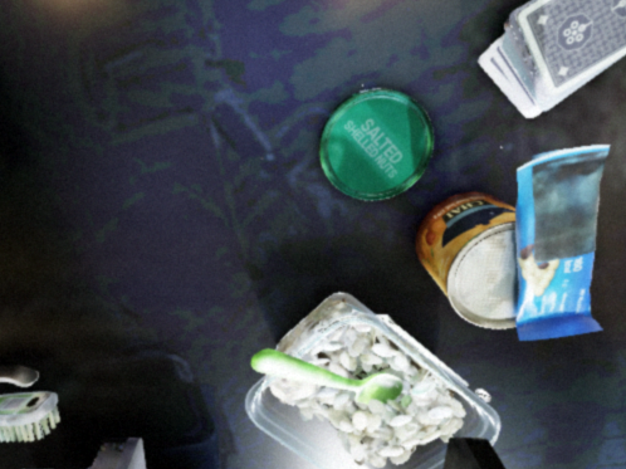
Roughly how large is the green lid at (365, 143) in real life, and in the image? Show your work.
Physical size ≈ 8.9 cm
Edge pixels: (318, 143), (433, 143)
Size in the image = 433 − 318 = 115 px
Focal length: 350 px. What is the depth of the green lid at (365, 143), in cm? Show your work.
Distance = focal length × physical size ÷ size in the image = 350 × 8.9 ÷ 115 = 27.1 cm
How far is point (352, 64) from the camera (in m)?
0.26
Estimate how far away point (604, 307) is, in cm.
31.9
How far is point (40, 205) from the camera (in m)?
0.30
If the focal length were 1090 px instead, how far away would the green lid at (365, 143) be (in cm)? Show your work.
Distance = focal length × physical size ÷ size in the image = 1090 × 8.9 ÷ 115 = 84.4 cm
